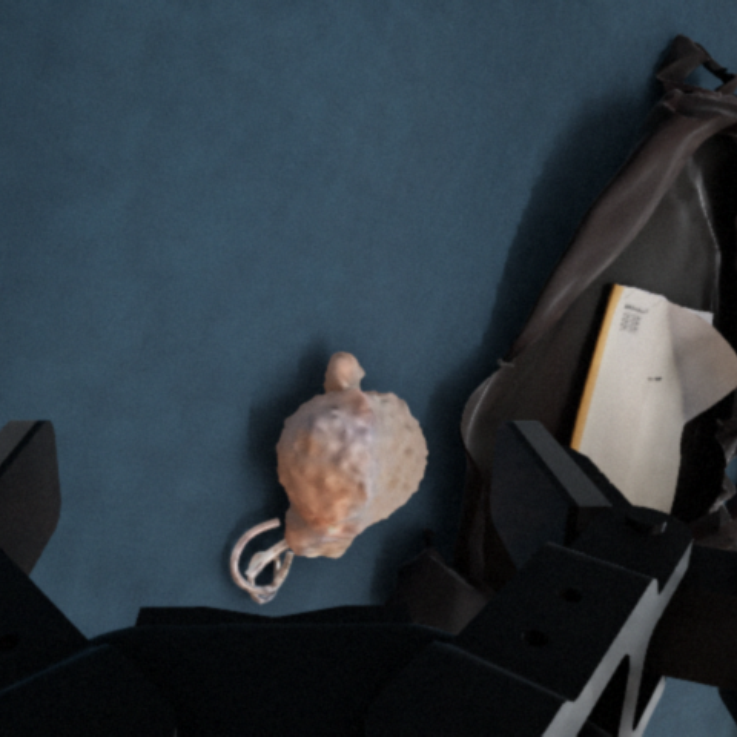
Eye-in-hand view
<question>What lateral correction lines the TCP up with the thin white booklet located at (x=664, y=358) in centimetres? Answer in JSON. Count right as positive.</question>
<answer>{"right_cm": 25.0}</answer>
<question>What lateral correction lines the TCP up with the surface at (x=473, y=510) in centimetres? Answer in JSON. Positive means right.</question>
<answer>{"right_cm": 9.3}</answer>
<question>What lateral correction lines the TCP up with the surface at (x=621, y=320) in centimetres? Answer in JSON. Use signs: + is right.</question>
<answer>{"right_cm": 19.7}</answer>
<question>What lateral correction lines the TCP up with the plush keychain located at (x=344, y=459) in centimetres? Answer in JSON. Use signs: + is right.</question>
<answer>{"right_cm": 2.3}</answer>
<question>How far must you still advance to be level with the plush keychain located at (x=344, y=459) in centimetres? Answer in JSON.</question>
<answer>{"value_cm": 11.3}</answer>
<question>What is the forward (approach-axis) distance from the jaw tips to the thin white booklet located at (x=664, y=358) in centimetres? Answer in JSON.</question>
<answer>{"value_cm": 32.6}</answer>
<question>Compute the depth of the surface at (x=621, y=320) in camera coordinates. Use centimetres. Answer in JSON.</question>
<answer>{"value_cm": 43.9}</answer>
